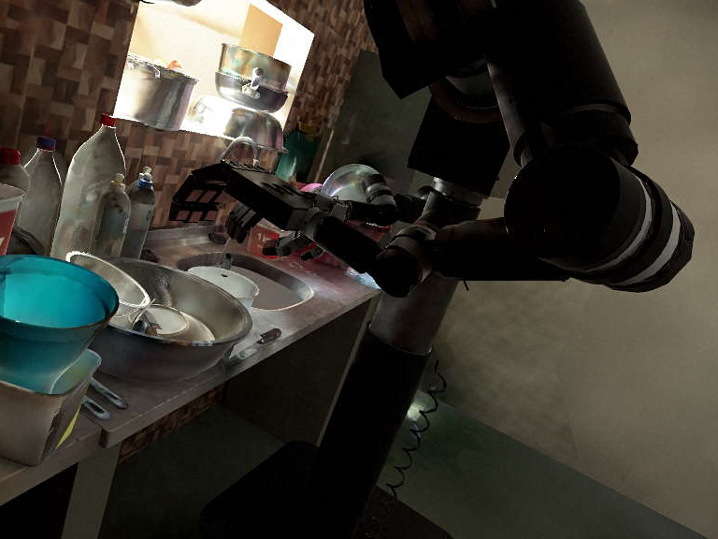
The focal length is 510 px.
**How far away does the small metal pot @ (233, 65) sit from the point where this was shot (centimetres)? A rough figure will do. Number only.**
155

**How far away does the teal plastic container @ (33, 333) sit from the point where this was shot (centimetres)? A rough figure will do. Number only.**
50

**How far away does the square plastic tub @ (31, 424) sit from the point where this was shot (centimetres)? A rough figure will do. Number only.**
55

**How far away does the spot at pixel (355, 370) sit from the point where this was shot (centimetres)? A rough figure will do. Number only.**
119

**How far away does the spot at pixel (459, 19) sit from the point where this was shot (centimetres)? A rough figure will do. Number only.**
61

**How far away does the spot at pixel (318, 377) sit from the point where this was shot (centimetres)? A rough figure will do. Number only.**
217

